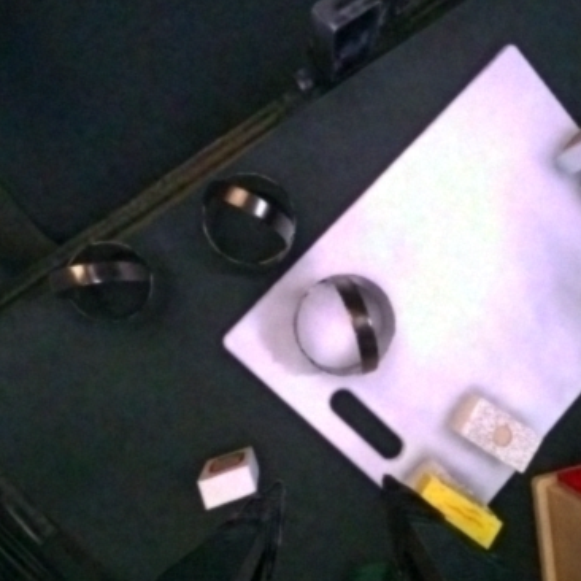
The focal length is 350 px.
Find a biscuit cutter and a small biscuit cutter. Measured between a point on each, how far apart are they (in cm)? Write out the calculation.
Biscuit cutter: pixel (250, 202), depth: about 20.5 cm
Small biscuit cutter: pixel (75, 280), depth: about 19.5 cm
Gap in the image plane: about 10.6 cm
Depth gap = 20.5 - 19.5 = 1.0 cm
Distance = sqrt(gap in the image plane^2 + depth gap^2) = sqrt(10.6^2 + 1.0^2) = 10.6 cm
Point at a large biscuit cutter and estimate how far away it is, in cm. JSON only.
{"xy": [383, 345], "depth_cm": 27.4}
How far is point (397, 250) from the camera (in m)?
0.294
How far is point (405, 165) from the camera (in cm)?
29.2
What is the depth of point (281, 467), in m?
0.291
